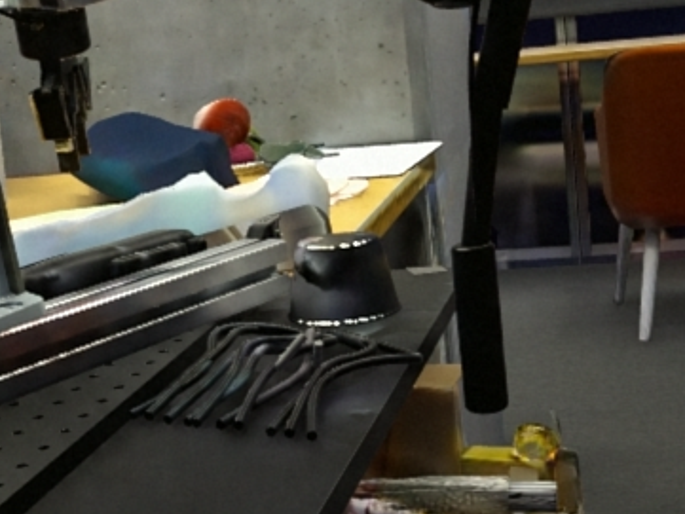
What is the distance between the camera and the glossy black tapered cylinder @ (351,283)?
1: 0.621 metres
2: 0.908 metres
2: 0.908 metres

In this picture, how far from the camera is the surface at (350,247)?
1: 0.909 metres
2: 1.767 metres
1: 0.909 metres

How much is the distance from the surface at (302,222) to the surface at (350,247)?
1: 0.142 metres
2: 0.275 metres
2: 0.275 metres

Tell me how far into the scene the surface at (188,420) sits, measured from the camera.
1: 1.857 metres
2: 0.713 metres
3: 1.151 metres
4: 0.442 metres
2: 0.713 metres

Along the viewing direction, how far away is the surface at (264,501)?
1: 1.300 metres
2: 2.836 metres
3: 0.596 metres
3: 0.596 metres

How far does the camera sit from the surface at (302,222)?
1: 0.325 metres
2: 0.619 metres
3: 1.181 metres
4: 0.170 metres
3: 1.181 metres

How far is the surface at (209,54) from where the picture was taken?
1: 2.057 metres
2: 4.371 metres
1: 2.057 metres

How far back from the lens is the surface at (101,63)?
1: 0.599 metres
2: 0.320 metres
3: 1.119 metres
4: 2.092 metres
4: 2.092 metres

